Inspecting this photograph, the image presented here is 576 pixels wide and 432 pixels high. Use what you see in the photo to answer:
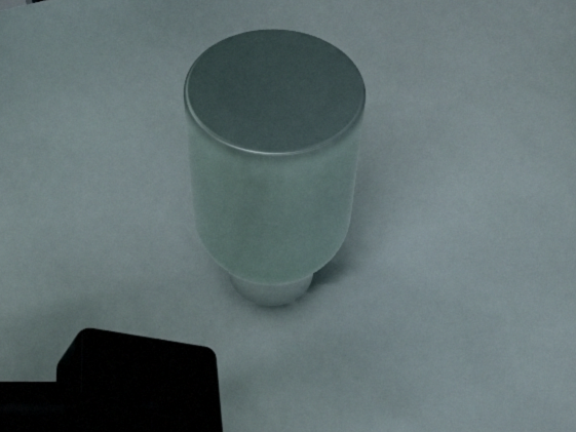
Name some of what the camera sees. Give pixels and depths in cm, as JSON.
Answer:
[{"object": "green metal bottle", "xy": [264, 111], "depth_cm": 35.1}]

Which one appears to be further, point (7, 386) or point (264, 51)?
point (264, 51)

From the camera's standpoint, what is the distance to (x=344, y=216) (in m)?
0.39

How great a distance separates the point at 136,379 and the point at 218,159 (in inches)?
4.84

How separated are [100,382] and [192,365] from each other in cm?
2.8

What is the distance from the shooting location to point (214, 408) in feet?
0.83

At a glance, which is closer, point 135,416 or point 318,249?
point 135,416

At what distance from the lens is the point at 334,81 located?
362 millimetres

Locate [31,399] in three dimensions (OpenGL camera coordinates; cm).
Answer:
(-6.5, -4.7, -23.4)

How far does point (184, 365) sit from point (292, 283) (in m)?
0.18

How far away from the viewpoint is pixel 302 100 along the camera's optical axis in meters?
0.36

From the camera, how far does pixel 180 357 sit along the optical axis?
257 millimetres

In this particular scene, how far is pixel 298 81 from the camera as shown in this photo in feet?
1.19

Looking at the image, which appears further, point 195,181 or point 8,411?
point 195,181

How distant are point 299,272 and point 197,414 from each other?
156 mm

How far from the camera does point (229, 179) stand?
35.4 centimetres

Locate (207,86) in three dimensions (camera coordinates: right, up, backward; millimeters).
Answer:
(-31, 50, -358)

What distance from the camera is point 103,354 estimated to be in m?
0.24
